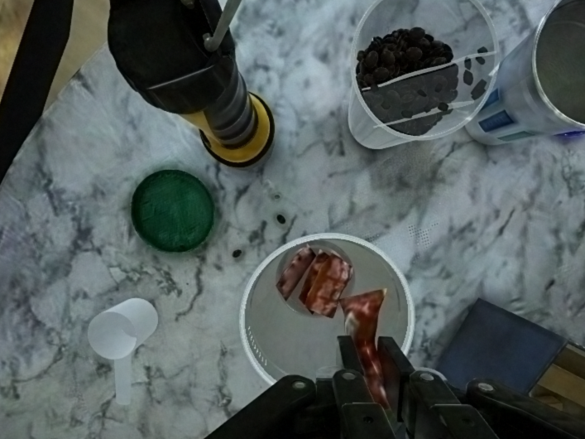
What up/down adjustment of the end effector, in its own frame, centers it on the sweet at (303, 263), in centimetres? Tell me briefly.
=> It's 1.5 centimetres up.
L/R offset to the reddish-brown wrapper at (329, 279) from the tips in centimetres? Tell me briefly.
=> Looks like 0.3 centimetres left.
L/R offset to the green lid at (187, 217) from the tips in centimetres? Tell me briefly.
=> Looks like 14.9 centimetres left.
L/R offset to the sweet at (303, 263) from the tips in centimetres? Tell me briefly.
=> Looks like 2.9 centimetres left.
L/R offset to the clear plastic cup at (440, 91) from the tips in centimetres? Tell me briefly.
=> Looks like 5.9 centimetres right.
